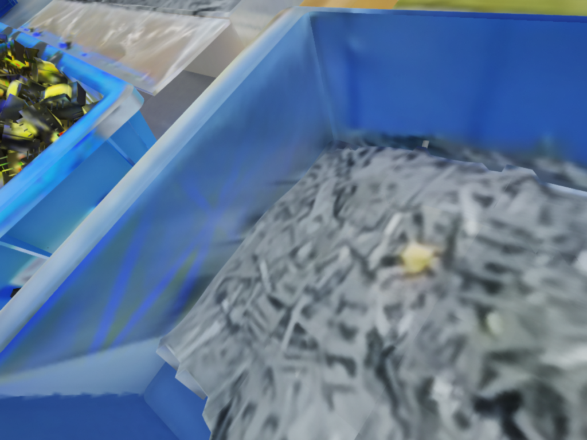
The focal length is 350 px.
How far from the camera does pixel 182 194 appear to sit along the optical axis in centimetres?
16.5

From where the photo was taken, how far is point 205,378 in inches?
6.20

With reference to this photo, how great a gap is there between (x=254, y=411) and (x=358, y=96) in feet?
0.555

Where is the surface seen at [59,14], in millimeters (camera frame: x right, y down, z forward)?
(-262, -230, 390)

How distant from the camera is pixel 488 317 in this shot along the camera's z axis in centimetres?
11.5

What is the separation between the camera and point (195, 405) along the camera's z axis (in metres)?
0.176

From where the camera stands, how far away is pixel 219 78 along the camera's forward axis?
0.176m

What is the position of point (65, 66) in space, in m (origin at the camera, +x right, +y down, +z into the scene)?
(-0.169, -0.114, 0.257)

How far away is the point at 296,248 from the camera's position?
17.2 centimetres

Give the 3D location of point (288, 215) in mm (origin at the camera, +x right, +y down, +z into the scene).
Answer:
(-3, -3, 196)

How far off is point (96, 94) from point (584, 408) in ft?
0.944

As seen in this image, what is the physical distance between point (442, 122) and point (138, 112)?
196 mm

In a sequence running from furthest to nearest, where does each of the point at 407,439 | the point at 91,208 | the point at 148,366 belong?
the point at 91,208
the point at 148,366
the point at 407,439

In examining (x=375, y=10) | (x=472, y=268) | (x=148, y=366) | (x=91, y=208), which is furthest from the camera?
(x=91, y=208)

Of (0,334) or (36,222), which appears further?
(36,222)

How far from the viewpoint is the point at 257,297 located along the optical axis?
0.543ft

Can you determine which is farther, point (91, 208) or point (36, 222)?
point (91, 208)

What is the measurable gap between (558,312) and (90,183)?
261 millimetres

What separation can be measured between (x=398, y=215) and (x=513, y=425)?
0.279ft

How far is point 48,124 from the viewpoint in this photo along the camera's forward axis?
0.225m

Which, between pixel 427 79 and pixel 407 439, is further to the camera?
pixel 427 79

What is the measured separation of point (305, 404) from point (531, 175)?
0.425ft

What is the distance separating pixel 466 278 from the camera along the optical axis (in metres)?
0.128
